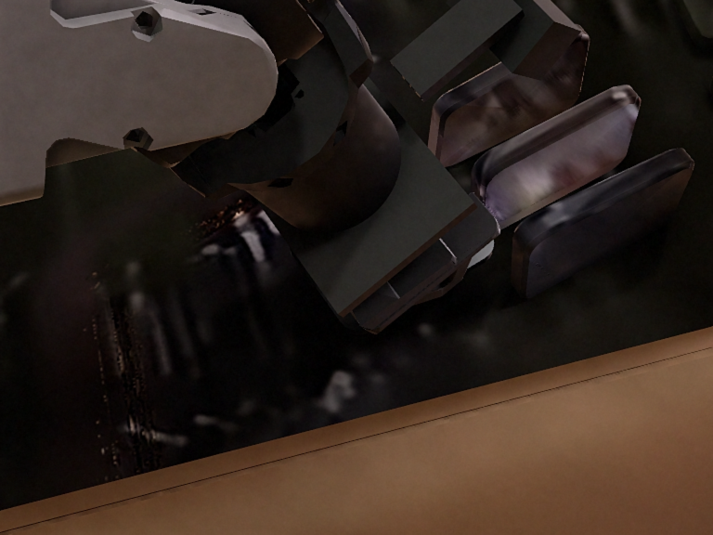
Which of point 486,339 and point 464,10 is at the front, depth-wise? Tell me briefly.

Point 464,10, I think.

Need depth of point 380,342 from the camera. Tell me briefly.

Close to 484 millimetres.

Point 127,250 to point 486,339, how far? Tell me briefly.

Straight line: 191 millimetres.

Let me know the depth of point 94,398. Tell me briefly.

484 millimetres.

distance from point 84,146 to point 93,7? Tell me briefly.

Approximately 36 millimetres.

